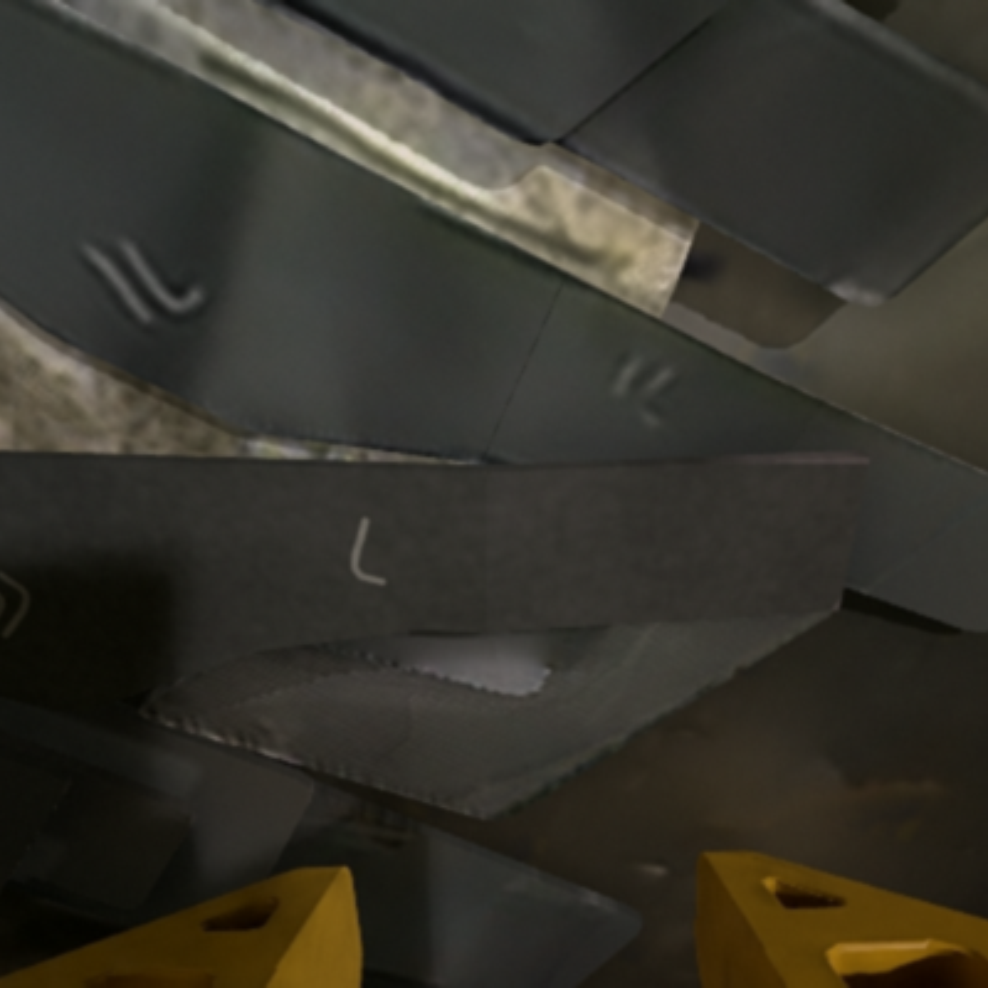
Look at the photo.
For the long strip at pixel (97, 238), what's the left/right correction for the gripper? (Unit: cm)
left by 5.5 cm
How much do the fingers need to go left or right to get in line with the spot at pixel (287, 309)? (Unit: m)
left by 0.031 m
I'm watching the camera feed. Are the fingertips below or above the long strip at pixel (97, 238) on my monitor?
below
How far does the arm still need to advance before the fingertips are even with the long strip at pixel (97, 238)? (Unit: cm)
4.7 cm
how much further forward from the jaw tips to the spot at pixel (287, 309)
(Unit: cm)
4.8 cm
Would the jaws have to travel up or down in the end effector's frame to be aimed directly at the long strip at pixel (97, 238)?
up
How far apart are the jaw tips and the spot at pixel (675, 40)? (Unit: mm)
97 mm
